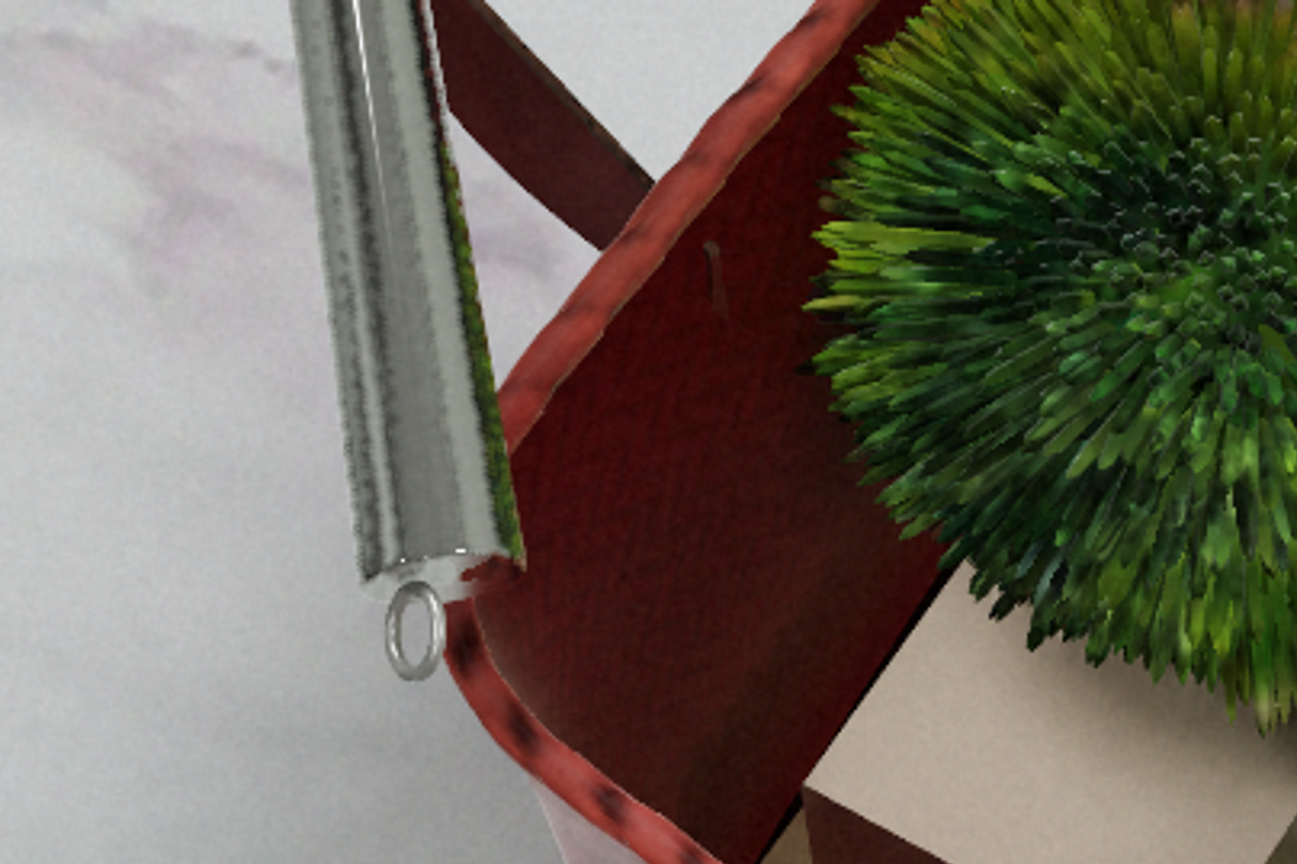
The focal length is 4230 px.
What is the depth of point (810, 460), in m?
0.645
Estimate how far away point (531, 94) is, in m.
0.613
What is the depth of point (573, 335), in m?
0.572
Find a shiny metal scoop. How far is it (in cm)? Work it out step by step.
Pixel: (364, 162)
Edge pixels: (331, 344), (484, 325)
Size in the image = sqrt((484 - 331)^2 + (344 - 325)^2) = 154 px
Physical size ≈ 1.9 cm
Depth = focal length * physical size / size in the image = 4230 * 1.9 / 154 = 52.2 cm
